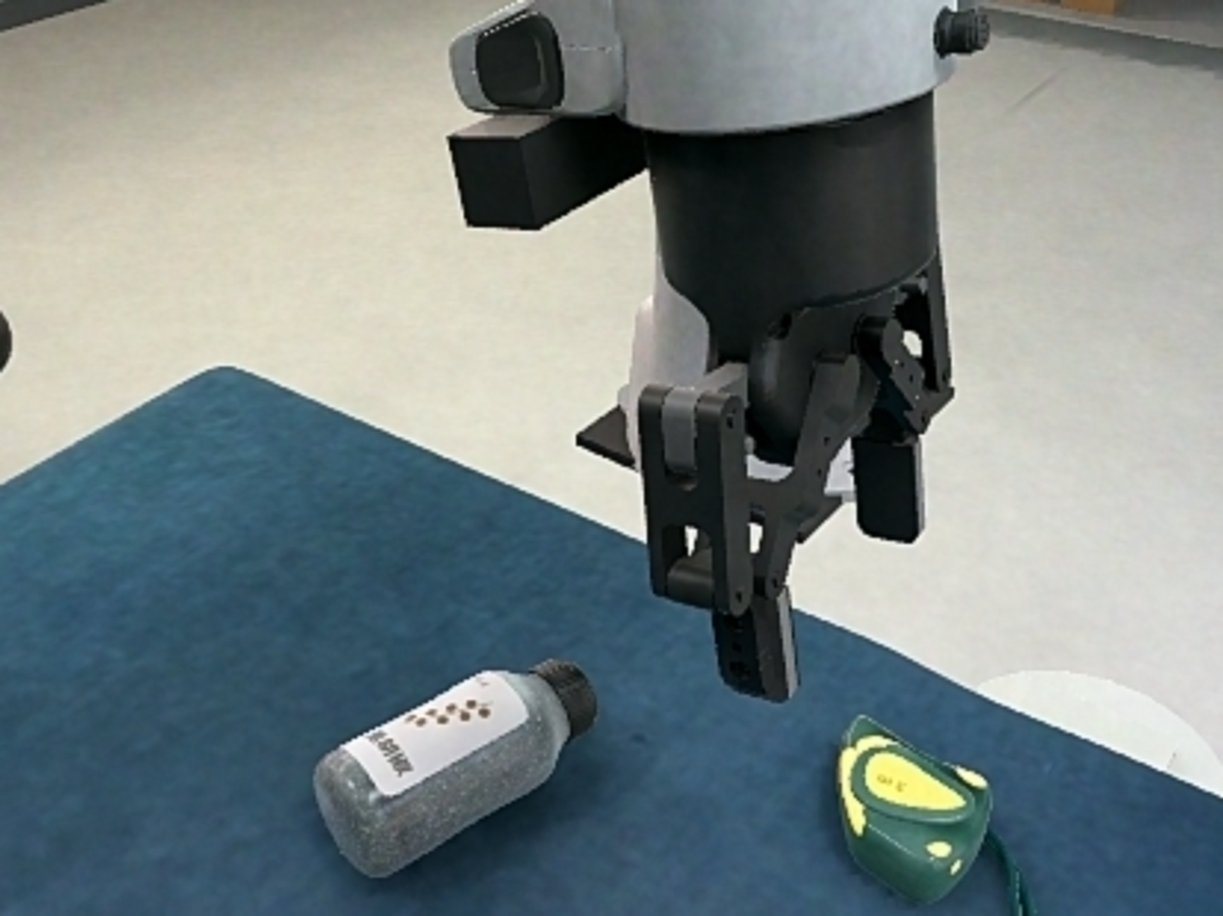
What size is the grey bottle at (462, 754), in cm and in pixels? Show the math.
Actual span ≈ 11.4 cm
Endpoints: (331, 830), (558, 700)
Apparent span = √((558 − 331)² + (830 − 700)²) = 262 px
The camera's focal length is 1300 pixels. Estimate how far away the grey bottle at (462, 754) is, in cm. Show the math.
Depth = focal length × actual span / apparent span = 1300 × 11.4 / 262 = 56.6 cm
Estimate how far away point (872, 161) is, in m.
0.311
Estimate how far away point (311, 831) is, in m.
0.595
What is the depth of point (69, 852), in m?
0.585
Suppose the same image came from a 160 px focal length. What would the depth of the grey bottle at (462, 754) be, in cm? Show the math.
Depth = focal length × actual span / apparent span = 160 × 11.4 / 262 = 7.0 cm
